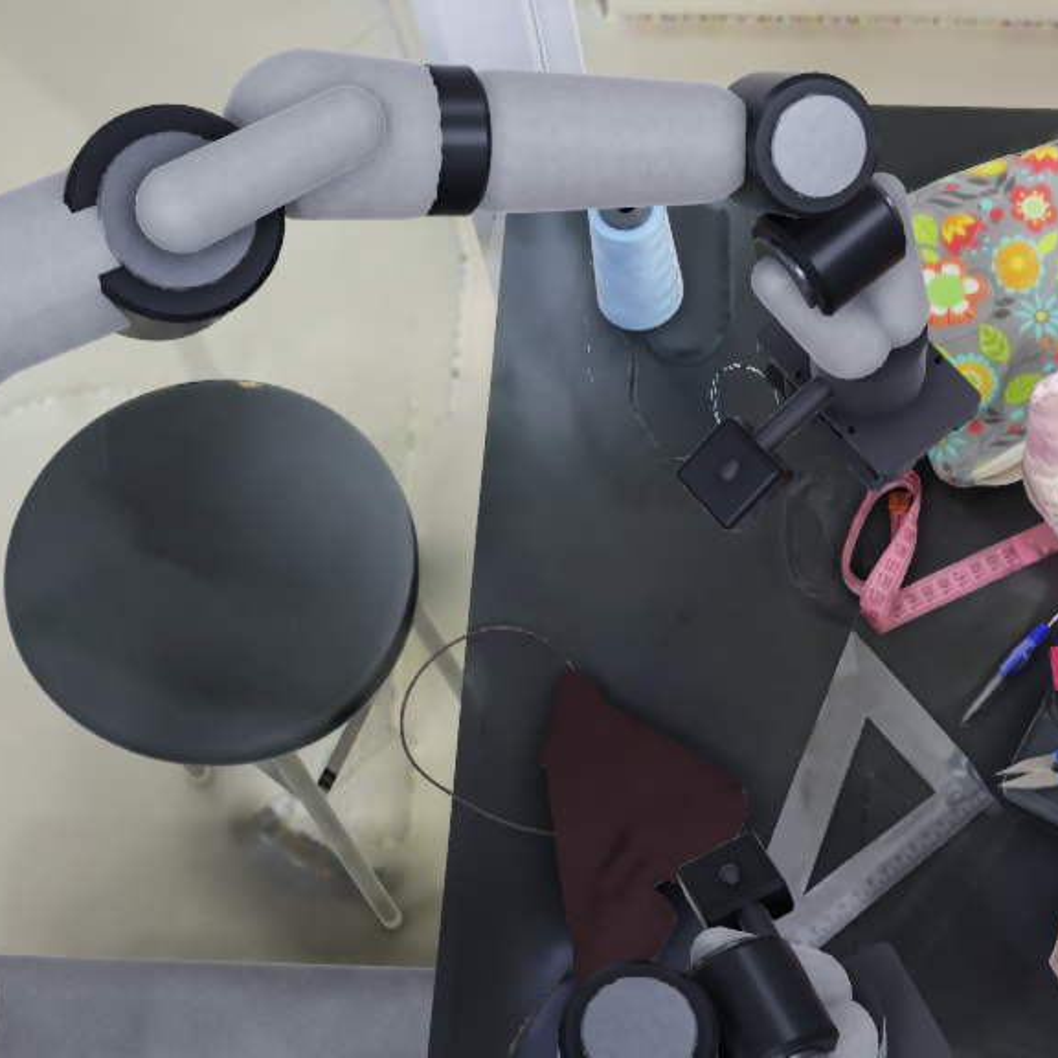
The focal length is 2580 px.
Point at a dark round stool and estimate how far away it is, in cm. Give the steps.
Position in the image: (149, 625)
Edge pixels: (177, 763), (380, 454)
Size in pixels = sqrt((380 - 177)^2 + (763 - 454)^2) = 370 px
Physical size ≈ 26.3 cm
Distance from the camera = focal length * physical size / size in pixels = 2580 * 26.3 / 370 = 183.4 cm
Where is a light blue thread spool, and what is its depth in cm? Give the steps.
Position in the image: (629, 265)
Edge pixels: (595, 272), (677, 263)
Size in pixels = sqrt((677 - 595)^2 + (272 - 263)^2) = 82 px
Physical size ≈ 4.7 cm
Distance from the camera = focal length * physical size / size in pixels = 2580 * 4.7 / 82 = 147.9 cm
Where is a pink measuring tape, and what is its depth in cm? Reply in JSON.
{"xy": [1007, 555], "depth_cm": 145.1}
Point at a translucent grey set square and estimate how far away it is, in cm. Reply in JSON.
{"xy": [858, 700], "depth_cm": 142.3}
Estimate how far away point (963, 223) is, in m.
1.472
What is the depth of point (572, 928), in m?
1.350
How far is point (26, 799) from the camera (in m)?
2.394
